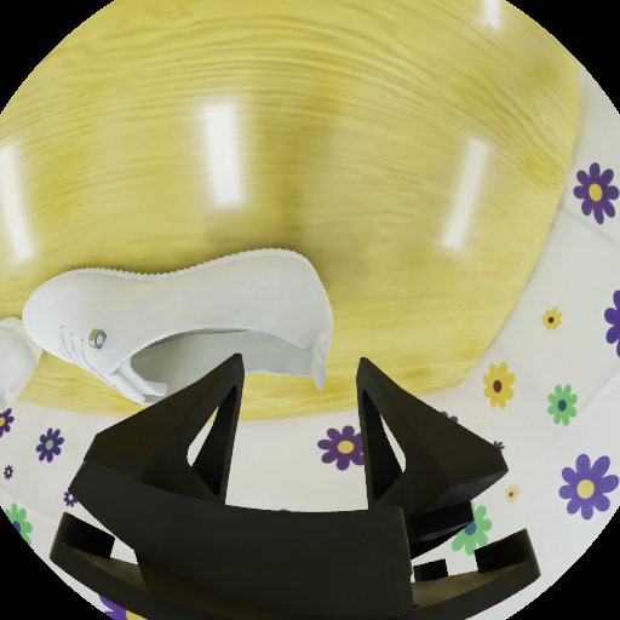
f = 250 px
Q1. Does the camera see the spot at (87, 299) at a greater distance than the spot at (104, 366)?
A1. yes

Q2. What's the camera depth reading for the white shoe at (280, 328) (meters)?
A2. 0.111

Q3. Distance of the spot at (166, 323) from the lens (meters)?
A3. 0.103

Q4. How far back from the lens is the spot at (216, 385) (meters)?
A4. 0.078

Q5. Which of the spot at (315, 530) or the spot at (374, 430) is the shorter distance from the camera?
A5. spot at (315, 530)

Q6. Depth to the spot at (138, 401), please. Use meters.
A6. 0.101

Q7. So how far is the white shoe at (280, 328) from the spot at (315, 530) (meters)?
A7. 0.086

